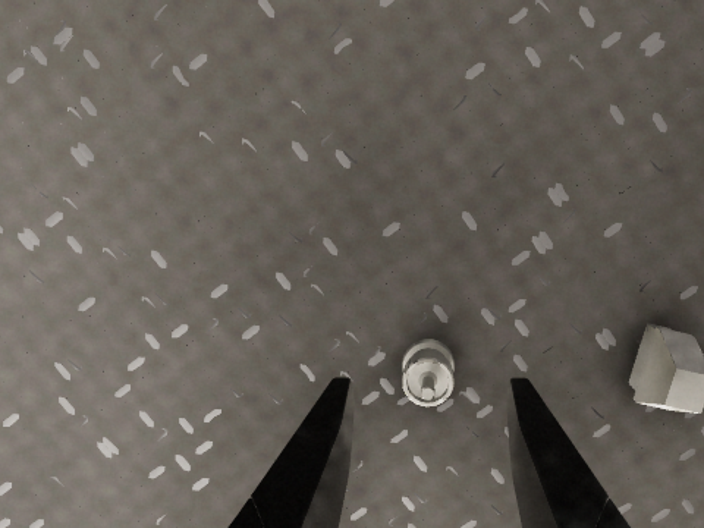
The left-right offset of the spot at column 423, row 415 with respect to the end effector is 0.002m to the left.
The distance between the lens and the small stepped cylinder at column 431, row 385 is 0.140m.
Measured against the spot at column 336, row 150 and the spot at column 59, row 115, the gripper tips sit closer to the spot at column 336, row 150.
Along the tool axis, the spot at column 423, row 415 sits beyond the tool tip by 0.017m.
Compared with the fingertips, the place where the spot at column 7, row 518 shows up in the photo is lower.
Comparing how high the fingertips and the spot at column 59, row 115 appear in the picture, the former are lower.
